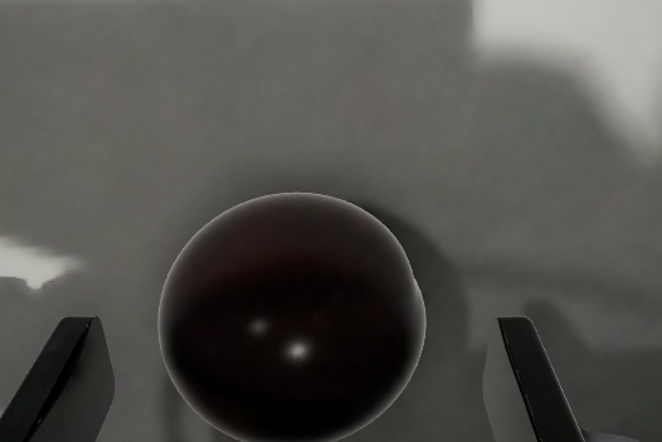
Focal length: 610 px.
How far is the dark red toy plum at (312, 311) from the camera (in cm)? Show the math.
Real size: about 4.9 cm
Endpoints: (167, 370), (412, 272)
Apparent size = sqrt((412 - 167)^2 + (370 - 272)^2) = 264 px
Distance = focal length * real size / apparent size = 610 * 4.9 / 264 = 11.3 cm
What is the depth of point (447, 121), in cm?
13.2
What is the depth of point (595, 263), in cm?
15.2
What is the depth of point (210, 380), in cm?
10.5
